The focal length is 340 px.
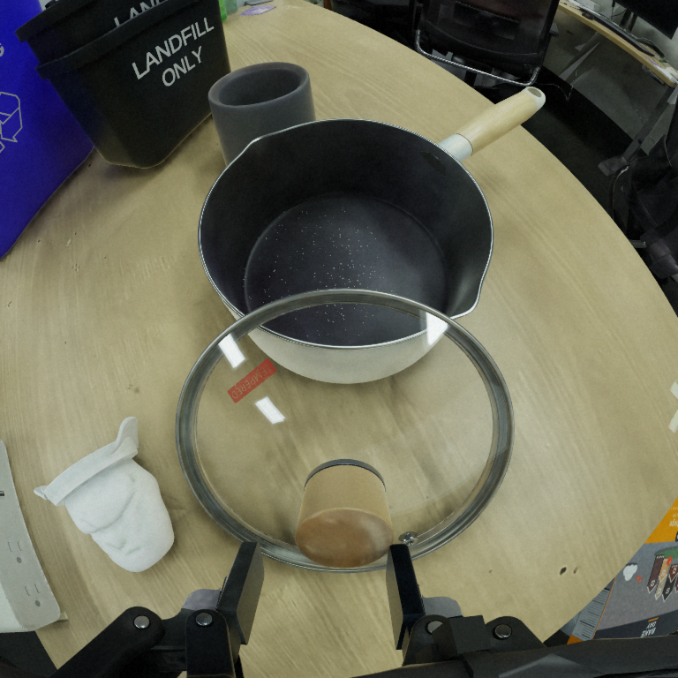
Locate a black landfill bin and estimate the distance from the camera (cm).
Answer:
(134, 91), 19.7 cm

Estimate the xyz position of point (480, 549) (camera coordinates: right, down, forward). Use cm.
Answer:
(9.3, 13.9, 17.8)

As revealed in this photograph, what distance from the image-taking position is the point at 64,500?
0.132m

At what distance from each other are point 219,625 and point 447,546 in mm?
164

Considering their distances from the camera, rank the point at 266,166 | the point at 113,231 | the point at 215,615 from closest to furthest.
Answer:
the point at 215,615 → the point at 266,166 → the point at 113,231

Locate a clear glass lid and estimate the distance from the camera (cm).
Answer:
(306,428), 12.9 cm

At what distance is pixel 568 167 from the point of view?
1.311 meters

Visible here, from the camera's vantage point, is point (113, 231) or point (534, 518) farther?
point (113, 231)

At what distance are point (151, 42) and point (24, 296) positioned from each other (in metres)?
0.283

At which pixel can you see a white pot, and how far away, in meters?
(321, 214), 0.257 meters

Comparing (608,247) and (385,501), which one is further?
(608,247)

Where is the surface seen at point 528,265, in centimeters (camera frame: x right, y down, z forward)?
(15.9, -6.2, 24.7)

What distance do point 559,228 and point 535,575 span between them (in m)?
0.297

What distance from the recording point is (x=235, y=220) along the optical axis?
212mm

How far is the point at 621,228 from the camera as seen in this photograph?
1.021 m

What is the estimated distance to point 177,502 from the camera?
19.1cm

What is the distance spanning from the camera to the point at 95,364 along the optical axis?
223 mm

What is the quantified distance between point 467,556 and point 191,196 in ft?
1.207

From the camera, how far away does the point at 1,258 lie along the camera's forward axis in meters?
0.269

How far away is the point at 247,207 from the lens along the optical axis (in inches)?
8.65
